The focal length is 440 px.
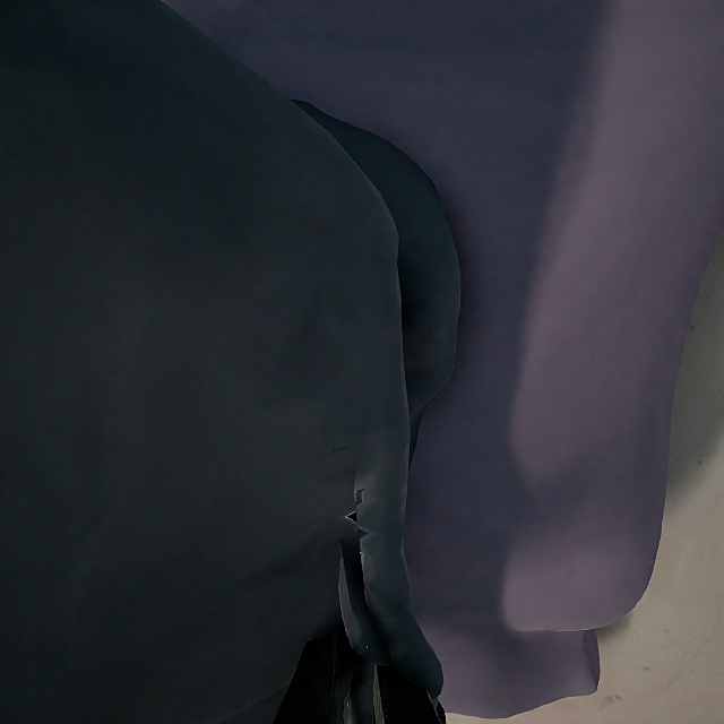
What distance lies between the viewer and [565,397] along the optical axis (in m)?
0.09

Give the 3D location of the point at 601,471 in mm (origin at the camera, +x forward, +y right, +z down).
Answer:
(95, 51, 23)

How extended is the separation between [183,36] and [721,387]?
145 millimetres

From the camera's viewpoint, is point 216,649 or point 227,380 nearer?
point 227,380

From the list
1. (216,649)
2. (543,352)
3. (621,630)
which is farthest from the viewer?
(621,630)

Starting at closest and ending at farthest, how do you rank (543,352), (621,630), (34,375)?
(34,375) → (543,352) → (621,630)

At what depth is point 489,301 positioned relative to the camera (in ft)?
0.29

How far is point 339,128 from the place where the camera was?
0.278 feet

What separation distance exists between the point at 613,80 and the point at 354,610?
96 mm

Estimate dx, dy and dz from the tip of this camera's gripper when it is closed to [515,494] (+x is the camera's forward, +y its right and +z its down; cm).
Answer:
(1.1, 3.6, -2.5)

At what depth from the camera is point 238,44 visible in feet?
0.28

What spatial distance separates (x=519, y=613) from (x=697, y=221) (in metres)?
0.10

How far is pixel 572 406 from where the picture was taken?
0.300 ft

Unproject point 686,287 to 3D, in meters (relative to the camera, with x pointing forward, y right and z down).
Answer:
(0.082, 0.060, -0.014)

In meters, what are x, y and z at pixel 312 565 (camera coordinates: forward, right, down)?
(0.074, -0.008, 0.034)

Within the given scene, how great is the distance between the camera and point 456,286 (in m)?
0.07

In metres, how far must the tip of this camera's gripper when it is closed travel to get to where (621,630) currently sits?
0.12

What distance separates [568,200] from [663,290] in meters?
0.02

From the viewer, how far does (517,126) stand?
0.257ft

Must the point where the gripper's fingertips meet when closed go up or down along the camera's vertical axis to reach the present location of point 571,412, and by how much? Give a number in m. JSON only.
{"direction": "up", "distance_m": 0.045}

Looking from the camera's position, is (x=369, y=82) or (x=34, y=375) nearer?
(x=34, y=375)

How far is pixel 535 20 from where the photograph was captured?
0.248ft

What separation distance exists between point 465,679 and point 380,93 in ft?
0.56

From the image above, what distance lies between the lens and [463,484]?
10.4 cm

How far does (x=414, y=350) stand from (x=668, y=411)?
0.06 meters

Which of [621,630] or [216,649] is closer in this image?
[216,649]

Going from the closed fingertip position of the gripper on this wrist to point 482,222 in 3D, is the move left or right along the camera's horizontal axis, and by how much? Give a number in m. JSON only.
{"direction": "right", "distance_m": 0.024}
